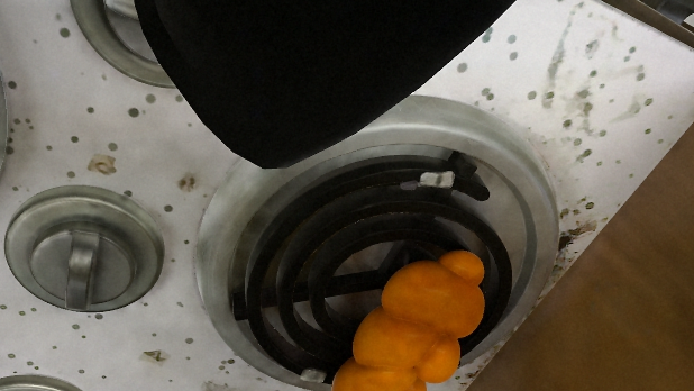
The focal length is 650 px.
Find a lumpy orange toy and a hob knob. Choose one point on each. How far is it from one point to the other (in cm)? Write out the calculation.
Lumpy orange toy: pixel (425, 345), depth ~ 22.1 cm
Hob knob: pixel (87, 248), depth ~ 21.0 cm
Difference in the image plane ~ 11.5 cm
Depth difference = 22.1 - 21.0 = 1.1 cm
Straight-line distance = sqrt(difference in the image plane**2 + depth difference**2) = sqrt(11.5**2 + 1.1**2) = 11.6 cm
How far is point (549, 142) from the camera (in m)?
0.23
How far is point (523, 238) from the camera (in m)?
0.24
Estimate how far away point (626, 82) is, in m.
0.21
